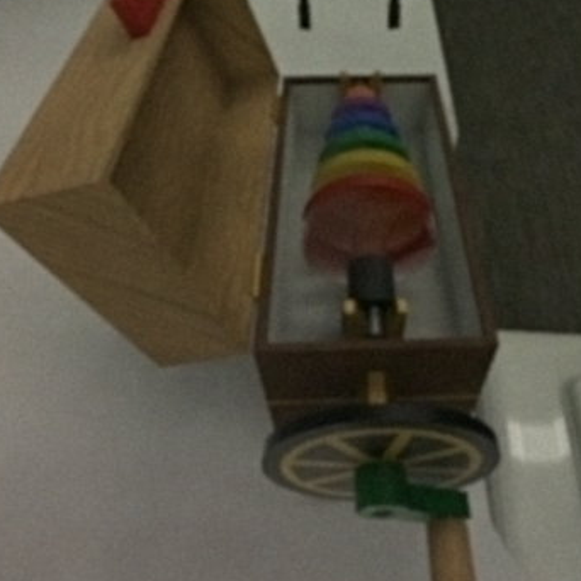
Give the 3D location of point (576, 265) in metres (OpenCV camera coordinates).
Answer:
(0.718, -0.070, 1.287)

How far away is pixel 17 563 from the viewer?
0.357m

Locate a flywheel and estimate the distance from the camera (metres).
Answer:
(330, 462), 0.231 metres

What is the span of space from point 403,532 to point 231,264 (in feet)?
0.632

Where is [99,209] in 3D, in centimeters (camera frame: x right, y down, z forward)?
(-5.4, -2.6, 16.4)

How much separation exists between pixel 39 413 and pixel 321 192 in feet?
0.862

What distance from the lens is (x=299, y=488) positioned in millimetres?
259

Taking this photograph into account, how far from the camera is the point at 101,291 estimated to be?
0.199 meters

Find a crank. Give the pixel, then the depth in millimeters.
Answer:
[444,556], 221 millimeters

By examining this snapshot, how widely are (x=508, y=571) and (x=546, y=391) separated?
551 mm

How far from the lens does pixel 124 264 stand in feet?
0.609

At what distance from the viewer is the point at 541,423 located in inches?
30.85

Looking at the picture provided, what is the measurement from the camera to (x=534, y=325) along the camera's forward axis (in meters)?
1.215

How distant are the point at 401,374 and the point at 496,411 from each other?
0.626m

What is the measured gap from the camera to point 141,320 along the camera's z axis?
21.4 centimetres

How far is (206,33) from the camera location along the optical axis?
0.319 m
